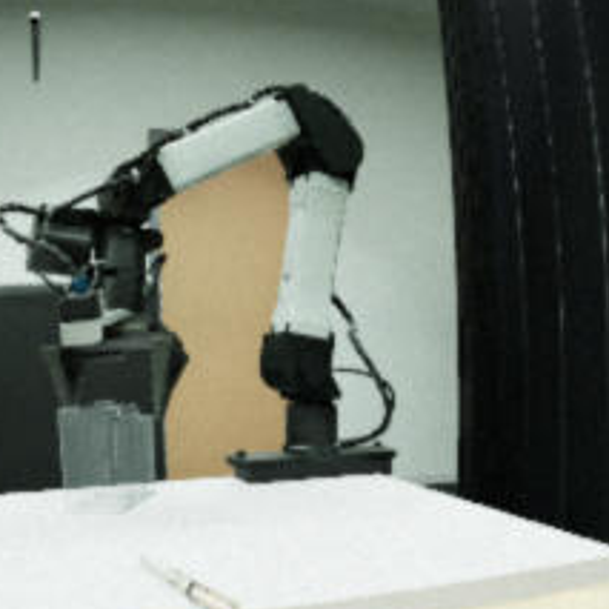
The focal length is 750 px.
I'm checking: the clear plastic pen holder @ column 118, row 450 further than 30 cm from the camera? Answer: yes
Which sits closer to the camera, the point at column 593, row 598 or the point at column 564, row 524, in this frame? Answer: point at column 593, row 598
Out of the point at column 130, row 344 and the point at column 464, row 361, which is closer in? Answer: point at column 130, row 344
The point at column 530, row 341 farther than the point at column 298, row 313 by in cm? Just the number. Answer: 136
For the log: distance between the point at column 464, row 361 and the clear plastic pen holder @ column 118, row 450 in cm? Just the number. Answer: 142
How far into the scene is the point at column 604, row 138, counting from the camera in cm? Just the number. Answer: 189
How far from the point at column 298, row 313 is the point at column 564, row 524 in cm? Just the number. Answer: 150
